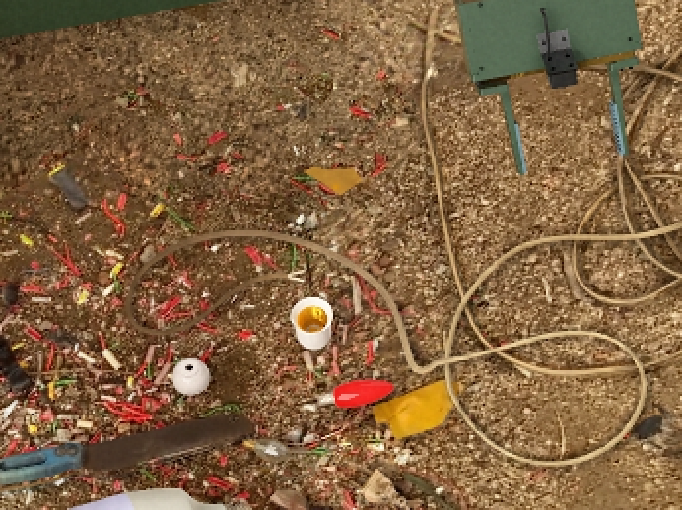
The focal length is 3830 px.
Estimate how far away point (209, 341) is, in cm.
363.6
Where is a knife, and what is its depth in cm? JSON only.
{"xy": [58, 463], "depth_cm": 353.9}
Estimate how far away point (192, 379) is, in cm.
359.3
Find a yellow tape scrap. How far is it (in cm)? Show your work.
Pixel: (428, 412)
Endpoints: (387, 423), (451, 399)
Size in pixels = √((451 − 387)² + (423 − 399)²) = 68 px
Real size ≈ 6.4 cm
Depth = focal length × real size / size in pixels = 3830 × 6.4 / 68 = 360.5 cm
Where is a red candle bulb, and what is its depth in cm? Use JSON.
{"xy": [353, 388], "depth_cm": 358.6}
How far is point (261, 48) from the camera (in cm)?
381.8
